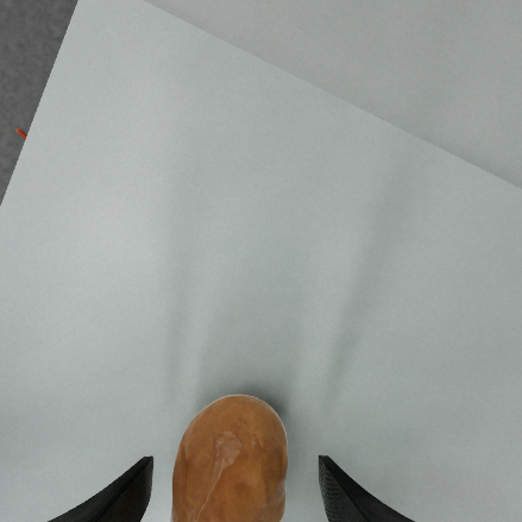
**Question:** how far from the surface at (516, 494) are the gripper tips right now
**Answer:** ~20.8 cm.

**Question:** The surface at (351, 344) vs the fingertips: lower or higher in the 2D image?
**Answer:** Higher.

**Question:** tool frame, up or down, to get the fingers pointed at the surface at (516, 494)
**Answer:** Down.

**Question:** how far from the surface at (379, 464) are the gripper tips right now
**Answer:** ~10.7 cm.

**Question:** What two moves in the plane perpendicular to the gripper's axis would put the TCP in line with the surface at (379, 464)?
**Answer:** 10.4 cm to the right; 1.1 cm down.

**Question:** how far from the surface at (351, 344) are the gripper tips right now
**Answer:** ~11.2 cm.

